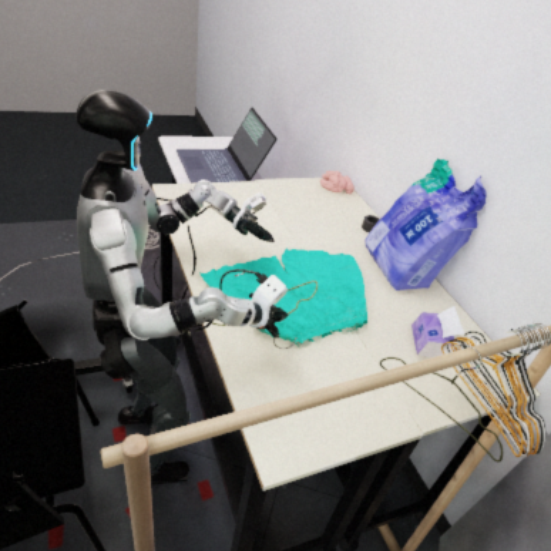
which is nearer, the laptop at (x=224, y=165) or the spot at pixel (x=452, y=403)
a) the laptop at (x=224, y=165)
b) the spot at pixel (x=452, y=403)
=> b
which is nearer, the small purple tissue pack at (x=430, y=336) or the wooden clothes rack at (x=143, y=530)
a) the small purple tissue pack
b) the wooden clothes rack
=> b
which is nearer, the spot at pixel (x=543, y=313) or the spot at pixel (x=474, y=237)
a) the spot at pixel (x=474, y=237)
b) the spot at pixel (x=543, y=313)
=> b
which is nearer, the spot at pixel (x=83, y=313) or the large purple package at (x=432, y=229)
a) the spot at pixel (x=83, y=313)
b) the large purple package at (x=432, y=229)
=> b
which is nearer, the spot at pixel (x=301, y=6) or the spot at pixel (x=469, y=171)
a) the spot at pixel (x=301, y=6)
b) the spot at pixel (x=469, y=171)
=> b
